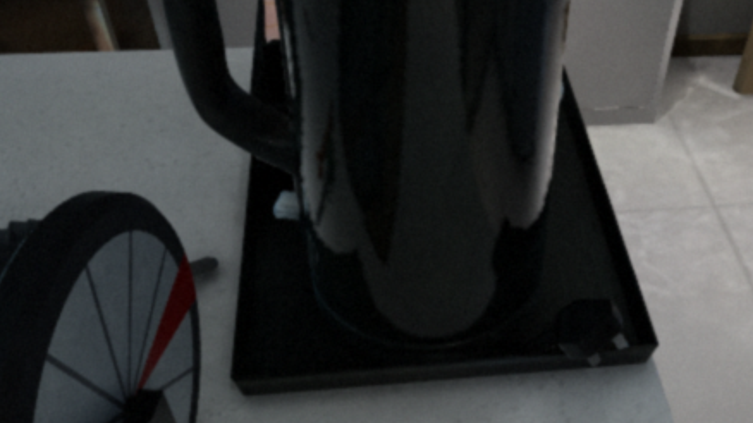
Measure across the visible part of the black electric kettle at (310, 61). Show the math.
Physical span ≈ 19.3 cm
Endpoints: (168, 32), (558, 112)
Span in the image = √((558 - 168)² + (112 - 32)²) = 398 px
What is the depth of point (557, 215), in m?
0.573
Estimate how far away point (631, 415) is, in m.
0.470
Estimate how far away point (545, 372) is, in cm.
48.8
